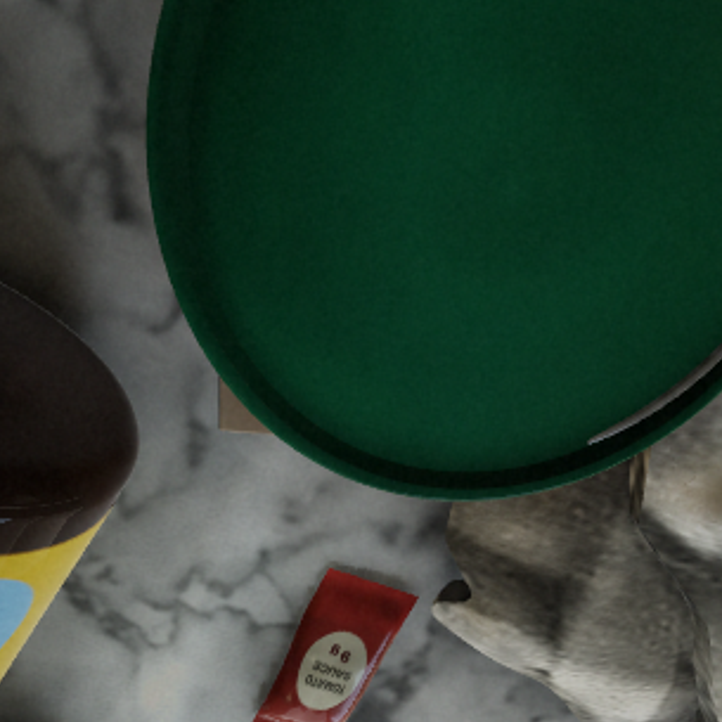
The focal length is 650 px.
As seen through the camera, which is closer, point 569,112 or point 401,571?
point 569,112

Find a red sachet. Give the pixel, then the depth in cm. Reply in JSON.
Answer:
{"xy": [358, 619], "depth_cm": 17.5}

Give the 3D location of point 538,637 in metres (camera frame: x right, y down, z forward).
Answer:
(0.045, 0.071, 0.158)

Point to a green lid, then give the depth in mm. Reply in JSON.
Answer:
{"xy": [616, 86], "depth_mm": 83}

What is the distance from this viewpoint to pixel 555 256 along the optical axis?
0.290 ft

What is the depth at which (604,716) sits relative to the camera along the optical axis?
179 mm

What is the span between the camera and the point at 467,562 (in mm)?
162

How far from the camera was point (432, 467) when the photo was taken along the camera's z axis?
0.10 meters

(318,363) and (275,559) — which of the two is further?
(275,559)

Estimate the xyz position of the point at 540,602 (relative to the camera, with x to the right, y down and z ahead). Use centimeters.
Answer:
(4.4, 6.0, 15.5)

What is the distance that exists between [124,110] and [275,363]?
0.09 meters

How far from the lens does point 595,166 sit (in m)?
0.09

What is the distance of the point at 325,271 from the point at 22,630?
97mm

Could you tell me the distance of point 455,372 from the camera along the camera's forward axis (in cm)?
9.2

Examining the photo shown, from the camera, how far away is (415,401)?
0.302 ft

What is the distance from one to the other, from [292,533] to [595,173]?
0.12m

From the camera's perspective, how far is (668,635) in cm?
15.1

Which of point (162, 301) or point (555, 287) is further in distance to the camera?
point (162, 301)

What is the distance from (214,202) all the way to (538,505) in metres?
0.10
